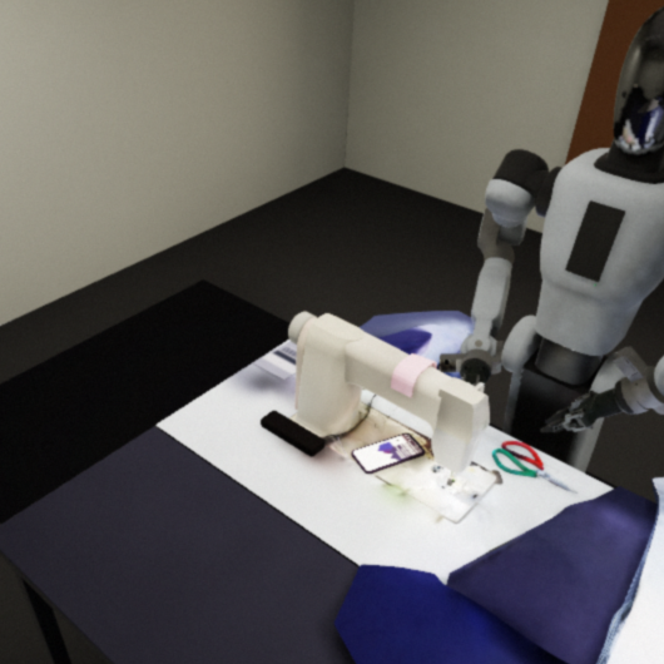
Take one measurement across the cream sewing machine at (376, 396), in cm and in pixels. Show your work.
Physical size: about 46.4 cm
Edges: (297, 349), (474, 455)
Size in pixels = sqrt((474 - 297)^2 + (455 - 349)^2) = 206 px
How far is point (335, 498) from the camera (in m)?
1.53
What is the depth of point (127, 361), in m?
3.14
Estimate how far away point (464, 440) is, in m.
1.43
